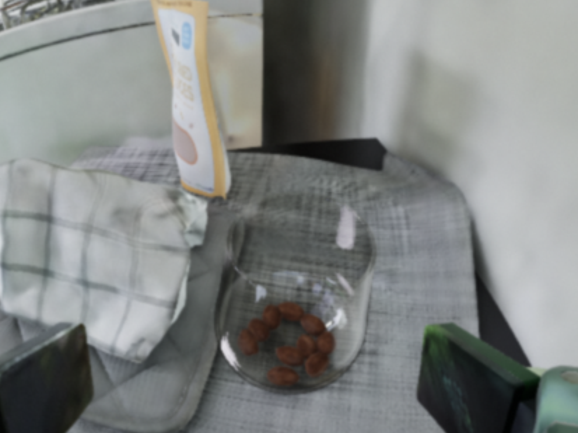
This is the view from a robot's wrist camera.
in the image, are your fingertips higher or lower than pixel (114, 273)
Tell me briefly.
In the image, the fingertips appear lower than pixel (114, 273).
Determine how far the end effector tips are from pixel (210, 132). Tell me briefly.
Estimated at 23.3 centimetres.
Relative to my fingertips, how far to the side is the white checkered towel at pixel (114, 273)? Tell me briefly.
That's 9.4 centimetres left.
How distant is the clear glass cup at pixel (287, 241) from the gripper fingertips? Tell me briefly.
Around 13.5 centimetres to the clear glass cup.
